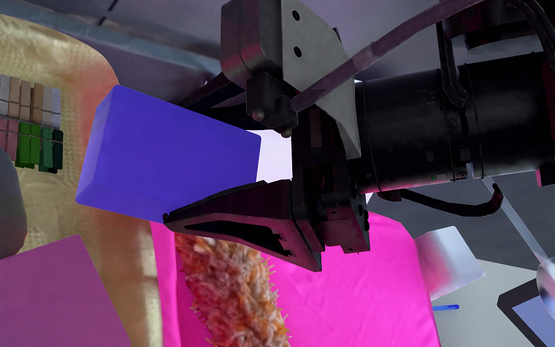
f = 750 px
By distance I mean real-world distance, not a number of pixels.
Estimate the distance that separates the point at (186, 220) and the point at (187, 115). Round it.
approx. 6 cm
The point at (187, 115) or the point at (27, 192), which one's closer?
the point at (187, 115)
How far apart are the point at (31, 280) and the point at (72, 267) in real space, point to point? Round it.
approx. 3 cm
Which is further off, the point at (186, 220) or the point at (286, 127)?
the point at (186, 220)
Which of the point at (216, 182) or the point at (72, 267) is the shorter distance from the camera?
the point at (216, 182)
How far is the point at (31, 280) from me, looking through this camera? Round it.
approx. 47 cm
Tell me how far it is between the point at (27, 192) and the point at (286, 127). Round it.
approx. 28 cm
